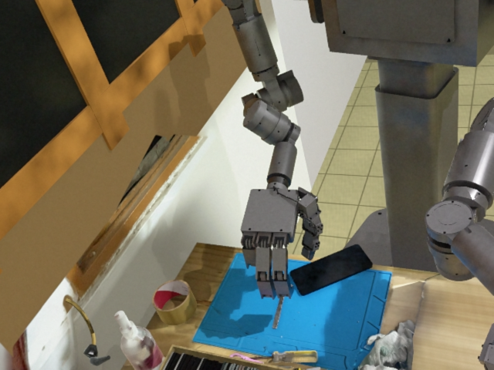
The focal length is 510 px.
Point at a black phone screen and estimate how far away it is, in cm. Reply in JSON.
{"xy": [337, 268], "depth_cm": 106.2}
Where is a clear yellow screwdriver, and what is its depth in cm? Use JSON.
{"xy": [296, 357], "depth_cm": 91.3}
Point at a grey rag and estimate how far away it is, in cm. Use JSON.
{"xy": [387, 350], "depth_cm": 87.5}
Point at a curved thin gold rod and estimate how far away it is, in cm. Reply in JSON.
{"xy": [91, 331], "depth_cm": 107.5}
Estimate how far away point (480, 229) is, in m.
0.649
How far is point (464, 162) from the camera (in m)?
0.767
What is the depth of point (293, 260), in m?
1.118
